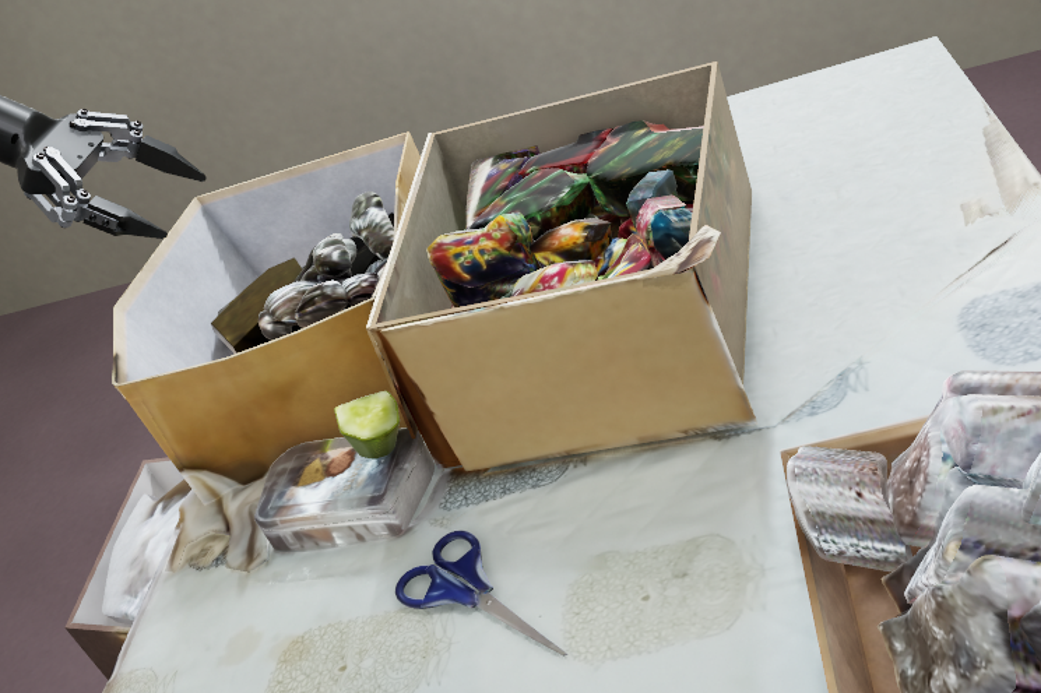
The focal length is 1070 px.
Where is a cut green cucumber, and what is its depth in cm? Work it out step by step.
Pixel: (372, 418)
Opposite edges: (361, 397), (381, 456)
Size in the image = √((381 - 361)² + (456 - 397)²) = 62 px
Actual size ≈ 4.9 cm
Distance = focal length · actual size / size in the image = 1070 · 4.9 / 62 = 84.6 cm
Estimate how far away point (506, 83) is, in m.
2.799
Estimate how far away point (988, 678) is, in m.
0.485
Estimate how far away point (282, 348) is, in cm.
86.0
